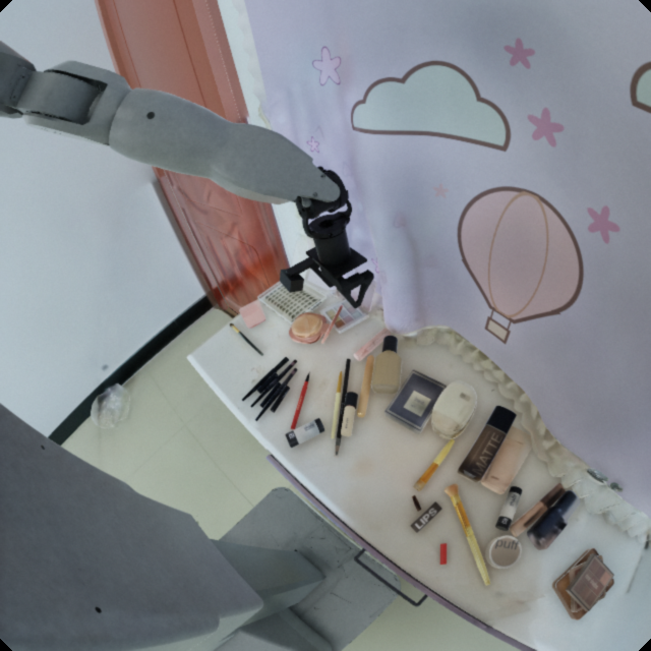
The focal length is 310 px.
**Question:** Need to know the nearer one: the beige foundation bottle at pixel (386, 379) or the white rounded block at pixel (448, 415).
**Answer:** The white rounded block.

**Question:** Is the plastic bag at pixel (111, 404) or the navy bottle at pixel (548, 527) the nearer one?
**Answer:** The navy bottle.

**Question:** How far away from the viewer does the dark blue palette case at pixel (404, 404) sit?
**Answer:** Roughly 47.3cm.

